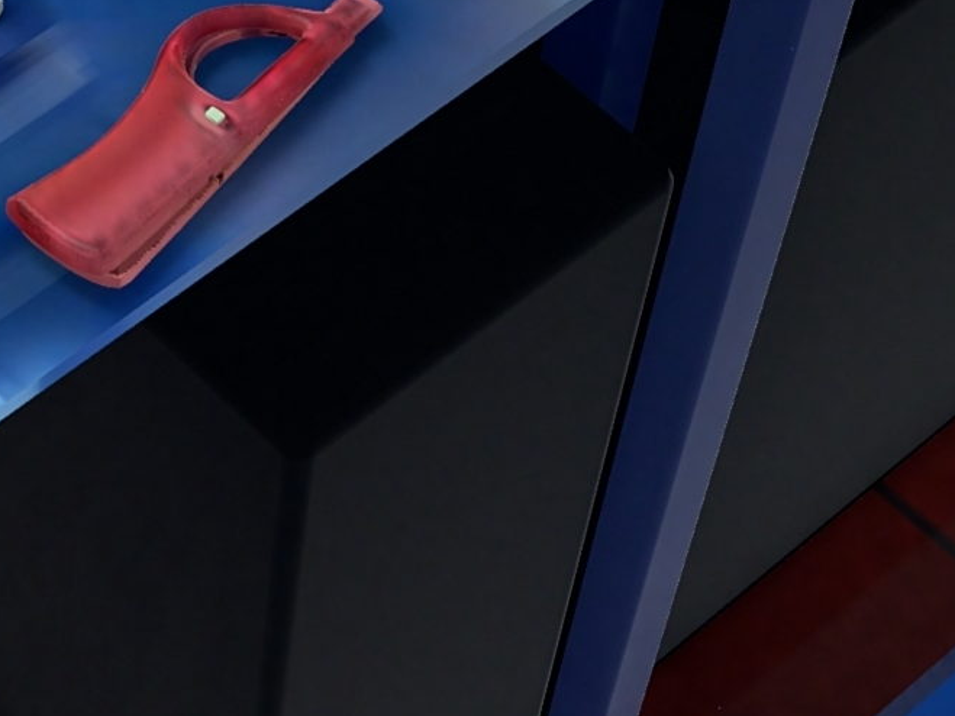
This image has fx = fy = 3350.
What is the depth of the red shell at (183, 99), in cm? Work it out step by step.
True size ≈ 4.3 cm
Opposite edges: (153, 69), (237, 155)
Size in the image = √((237 − 153)² + (155 − 69)²) = 120 px
Distance from the camera = focal length × true size ÷ size in the image = 3350 × 4.3 ÷ 120 = 120.0 cm
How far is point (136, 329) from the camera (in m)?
1.353
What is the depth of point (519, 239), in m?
1.362
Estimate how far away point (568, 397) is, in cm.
147.1
